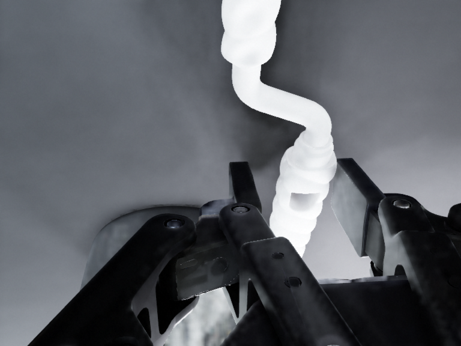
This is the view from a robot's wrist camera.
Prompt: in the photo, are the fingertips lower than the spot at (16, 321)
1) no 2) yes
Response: 1)

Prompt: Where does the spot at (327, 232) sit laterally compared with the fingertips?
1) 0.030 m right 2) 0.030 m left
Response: 1)

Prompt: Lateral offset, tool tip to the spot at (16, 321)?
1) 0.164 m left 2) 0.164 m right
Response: 1)

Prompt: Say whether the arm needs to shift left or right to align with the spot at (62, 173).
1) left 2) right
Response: 1)

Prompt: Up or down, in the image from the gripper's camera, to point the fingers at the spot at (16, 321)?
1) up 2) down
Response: 2)

